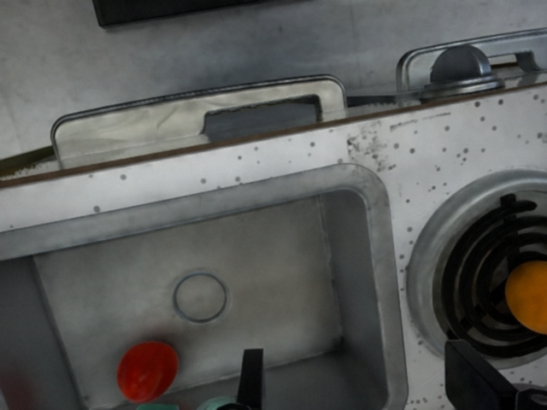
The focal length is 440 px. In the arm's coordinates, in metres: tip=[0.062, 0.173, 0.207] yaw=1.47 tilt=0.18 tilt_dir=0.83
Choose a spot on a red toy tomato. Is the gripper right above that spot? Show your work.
Red toy tomato: pixel (158, 366)
Spot straight below the gripper: (277, 229)
Error right in the picture ~ -0.091 m
Error up in the picture ~ -0.083 m
Picture right, in the arm's axes = (cos(yaw), sin(yaw)) = (cos(1.47), sin(1.47)) = (0.101, 0.995)
Picture up, in the arm's axes = (-sin(yaw), cos(yaw)) = (-0.995, 0.101)
Move = error right * picture right + error up * picture up = -0.091 * (0.101, 0.995) + (-0.083) * (-0.995, 0.101) = (0.073, -0.099) m
Target = tip + move = (0.062, 0.173) + (0.073, -0.099) = (0.135, 0.074) m
Length of the move = sqrt(0.073**2 + (-0.099)**2) = 0.123 m
Lined up (within 0.02 m)? 0.123 >= 0.02, so no
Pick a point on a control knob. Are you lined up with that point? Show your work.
Control knob: pixel (454, 73)
Spot straight below the gripper: (277, 229)
Error right in the picture ~ 0.127 m
Error up in the picture ~ 0.105 m
Picture right, in the arm's axes = (cos(yaw), sin(yaw)) = (cos(1.47), sin(1.47)) = (0.101, 0.995)
Picture up, in the arm's axes = (-sin(yaw), cos(yaw)) = (-0.995, 0.101)
Move = error right * picture right + error up * picture up = 0.127 * (0.101, 0.995) + 0.105 * (-0.995, 0.101) = (-0.092, 0.137) m
Target = tip + move = (0.062, 0.173) + (-0.092, 0.137) = (-0.030, 0.310) m
Length of the move = sqrt((-0.092)**2 + 0.137**2) = 0.165 m
Lined up (within 0.02 m)? 0.165 >= 0.02, so no
